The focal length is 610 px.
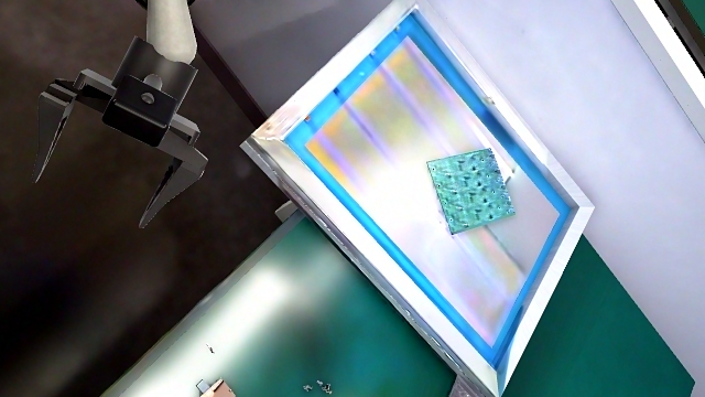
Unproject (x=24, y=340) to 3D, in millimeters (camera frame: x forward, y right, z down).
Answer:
(1271, -688, 297)

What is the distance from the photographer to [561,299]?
41.13 inches

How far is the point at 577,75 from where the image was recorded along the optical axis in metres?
0.990

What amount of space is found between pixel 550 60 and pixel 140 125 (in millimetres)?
775

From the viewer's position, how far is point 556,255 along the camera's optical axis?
1.005 metres

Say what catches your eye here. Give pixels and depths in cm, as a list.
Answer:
- green board (464, 172): 96.8 cm

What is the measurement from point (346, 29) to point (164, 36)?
2.709 feet

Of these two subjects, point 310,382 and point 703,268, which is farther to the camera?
point 703,268

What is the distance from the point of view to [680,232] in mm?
1033

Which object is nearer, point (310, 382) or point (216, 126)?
point (310, 382)

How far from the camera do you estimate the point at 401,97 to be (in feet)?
3.108

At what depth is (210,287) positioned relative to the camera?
1.504 meters

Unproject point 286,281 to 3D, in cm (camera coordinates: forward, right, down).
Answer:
(79.0, -8.5, 10.8)

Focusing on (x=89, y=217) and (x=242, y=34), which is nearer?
(x=89, y=217)

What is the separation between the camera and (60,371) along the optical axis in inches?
50.75

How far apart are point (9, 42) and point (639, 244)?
56.27 inches

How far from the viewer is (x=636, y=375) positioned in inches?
43.00

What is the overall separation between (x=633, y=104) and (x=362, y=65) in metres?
0.433
